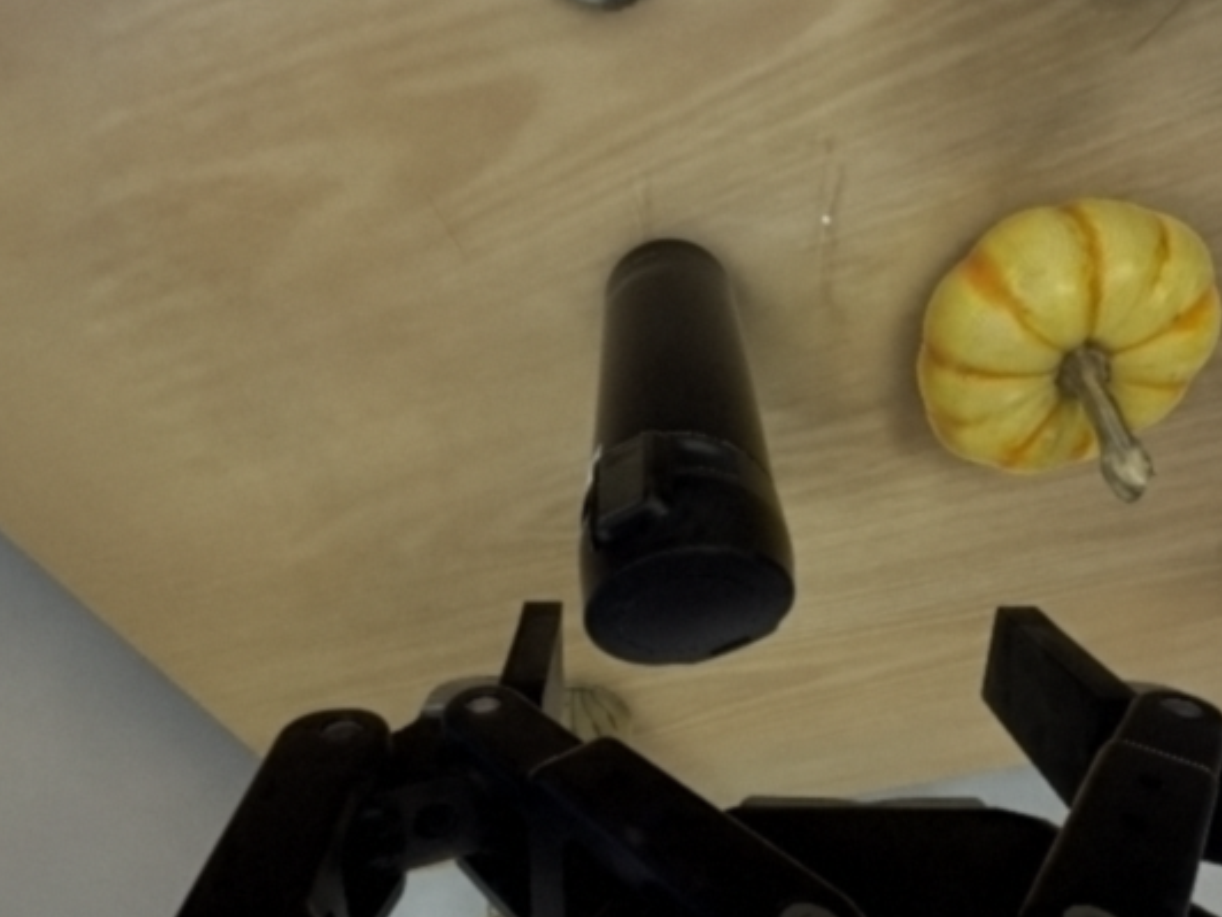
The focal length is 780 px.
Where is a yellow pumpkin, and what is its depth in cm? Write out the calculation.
Pixel: (1062, 288)
Endpoints: (1029, 472), (1107, 200)
Apparent size = √((1107 − 1029)² + (472 − 200)²) = 283 px
Physical size ≈ 11.9 cm
Depth = focal length × physical size ÷ apparent size = 780 × 11.9 ÷ 283 = 32.8 cm
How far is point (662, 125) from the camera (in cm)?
33.6
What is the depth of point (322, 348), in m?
0.402
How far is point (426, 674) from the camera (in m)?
0.567
